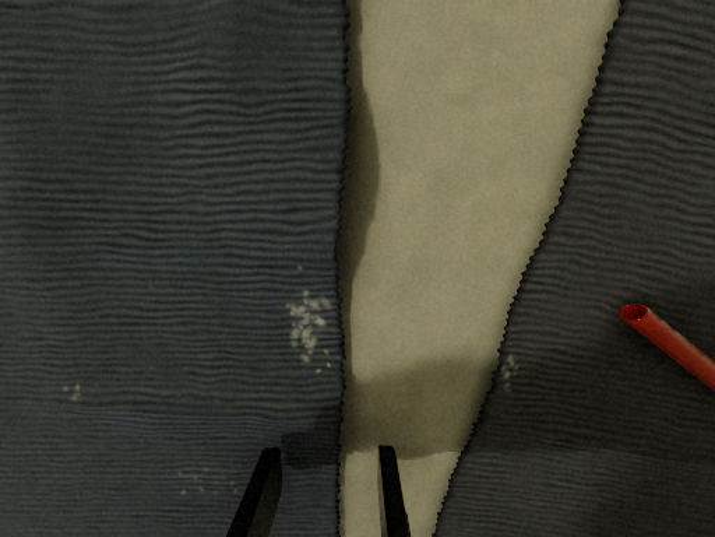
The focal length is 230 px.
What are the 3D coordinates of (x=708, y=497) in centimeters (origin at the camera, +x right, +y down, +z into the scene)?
(15.9, 10.3, 10.4)

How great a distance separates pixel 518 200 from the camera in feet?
0.270

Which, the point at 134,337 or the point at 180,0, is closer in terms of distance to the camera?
the point at 180,0

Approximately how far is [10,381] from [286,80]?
0.157 meters

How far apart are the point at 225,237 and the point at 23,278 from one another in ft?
0.248

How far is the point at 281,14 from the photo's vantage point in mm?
67

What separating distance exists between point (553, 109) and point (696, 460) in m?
0.156

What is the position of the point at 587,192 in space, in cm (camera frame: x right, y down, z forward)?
(7.9, -2.6, 7.9)

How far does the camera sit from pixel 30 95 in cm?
7.2

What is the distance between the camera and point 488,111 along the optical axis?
0.253 feet

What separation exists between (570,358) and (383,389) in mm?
75

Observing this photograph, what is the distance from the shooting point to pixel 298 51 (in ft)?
0.228

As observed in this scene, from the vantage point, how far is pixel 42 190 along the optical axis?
74 mm

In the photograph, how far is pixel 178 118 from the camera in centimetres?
7.3

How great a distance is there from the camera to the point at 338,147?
6.9 centimetres

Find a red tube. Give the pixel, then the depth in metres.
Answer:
[664, 336], 0.079 metres
